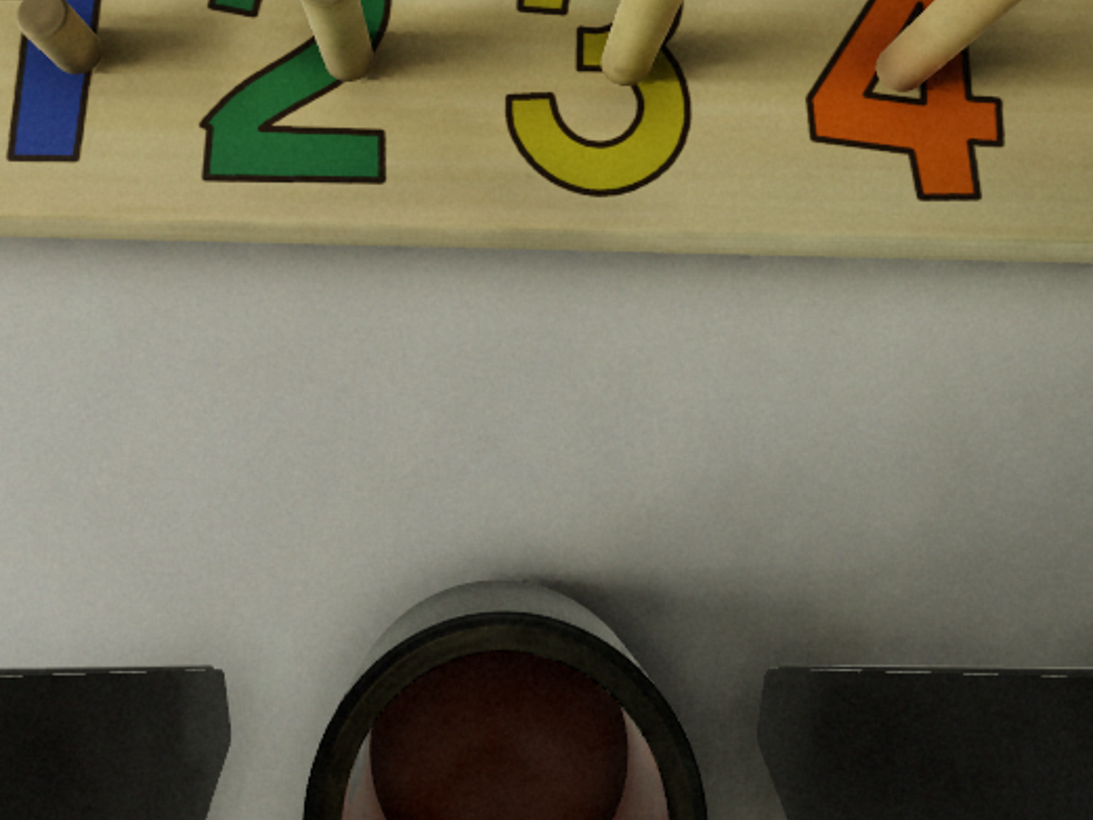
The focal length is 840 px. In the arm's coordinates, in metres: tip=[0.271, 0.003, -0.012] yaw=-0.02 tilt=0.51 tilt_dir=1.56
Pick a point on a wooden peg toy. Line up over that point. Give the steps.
Wooden peg toy: at (521, 93)
Going straight down, the gripper lands at: (492, 669)
Offset right in the image ≈ 0.004 m
Offset up in the image ≈ 0.084 m
Image right, in the arm's axes = (cos(yaw), sin(yaw)) = (cos(-0.02), sin(-0.02)) = (1.000, -0.020)
Image up, in the arm's axes = (-sin(yaw), cos(yaw)) = (0.020, 1.000)
Move = offset right * image right + offset up * image up = 0.004 * (1.000, -0.020) + 0.084 * (0.020, 1.000) = (0.006, 0.084) m
New position = tip + move = (0.271, 0.003) + (0.006, 0.084) = (0.277, 0.087) m
Length of the move = sqrt(0.006^2 + 0.084^2) = 0.084 m
Lined up before the move (within 0.02 m)? 0.084 >= 0.02, so no
